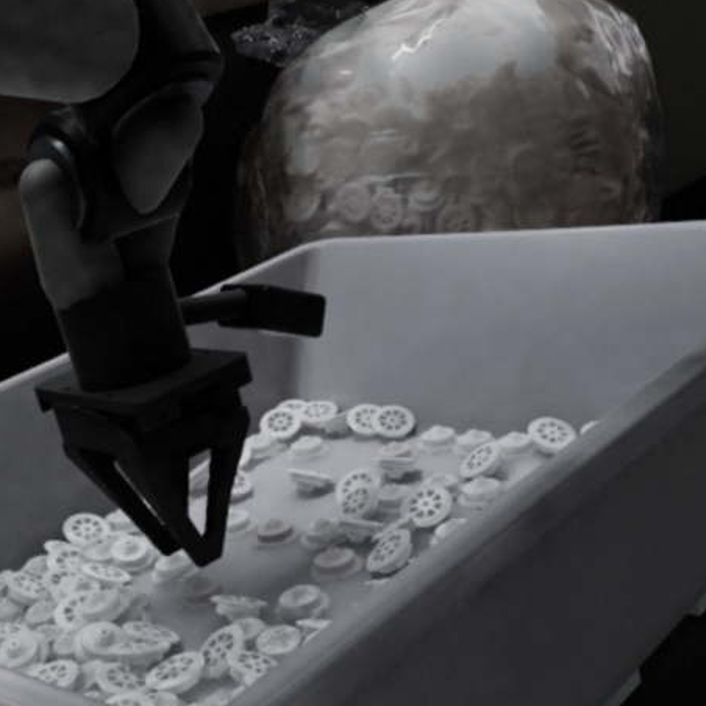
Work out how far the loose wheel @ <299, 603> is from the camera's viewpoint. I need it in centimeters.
I'd say 58.5 cm.

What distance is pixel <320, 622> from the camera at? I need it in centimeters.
Its depth is about 55.0 cm.

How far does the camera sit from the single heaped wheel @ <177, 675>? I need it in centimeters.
The camera is 53.8 cm from the single heaped wheel @ <177, 675>.

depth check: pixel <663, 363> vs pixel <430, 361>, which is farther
Pixel <430, 361>, I'd say.

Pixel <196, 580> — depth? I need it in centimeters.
62.3 cm or so.

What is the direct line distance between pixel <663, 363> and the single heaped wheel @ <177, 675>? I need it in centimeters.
It's about 32.6 cm.

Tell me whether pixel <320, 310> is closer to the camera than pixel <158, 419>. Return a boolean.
false

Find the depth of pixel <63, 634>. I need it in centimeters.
The depth is 59.5 cm.

